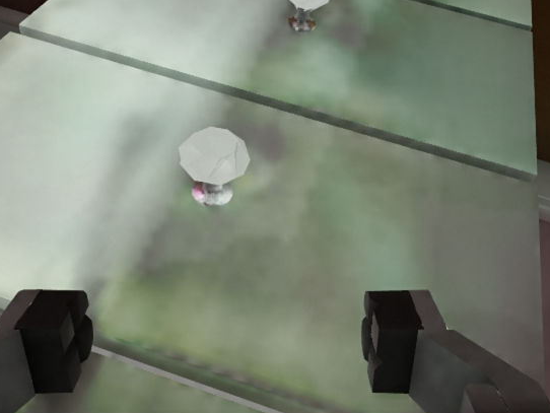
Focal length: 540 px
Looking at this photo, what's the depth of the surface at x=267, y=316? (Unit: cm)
19.2 centimeters.

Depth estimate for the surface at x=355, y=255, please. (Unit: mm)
215 millimeters.

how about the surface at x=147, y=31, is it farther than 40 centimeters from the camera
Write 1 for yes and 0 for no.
0

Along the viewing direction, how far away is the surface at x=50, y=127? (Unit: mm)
240 millimeters.

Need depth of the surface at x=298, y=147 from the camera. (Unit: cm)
25.1 centimeters.

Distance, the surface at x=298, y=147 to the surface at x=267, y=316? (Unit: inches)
3.5 inches.

